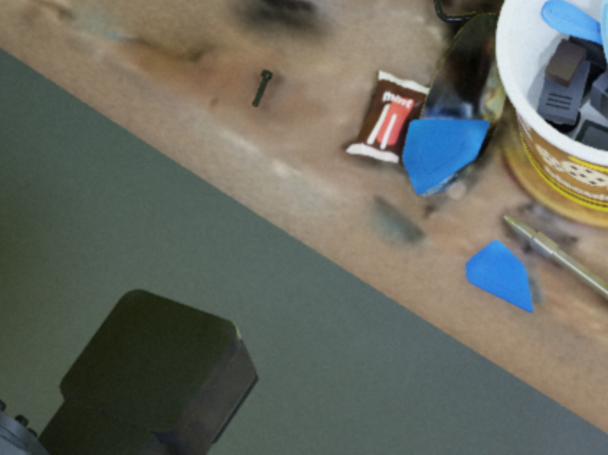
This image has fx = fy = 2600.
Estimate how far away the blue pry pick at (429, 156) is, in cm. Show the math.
True span ≈ 3.1 cm
Opposite edges: (401, 156), (476, 156)
Apparent span = 476 − 401 = 75 px
Distance from the camera = focal length × true span ÷ apparent span = 2600 × 3.1 ÷ 75 = 107.5 cm
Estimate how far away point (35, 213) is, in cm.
110.1
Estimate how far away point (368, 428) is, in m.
1.053
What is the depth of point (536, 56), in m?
1.117
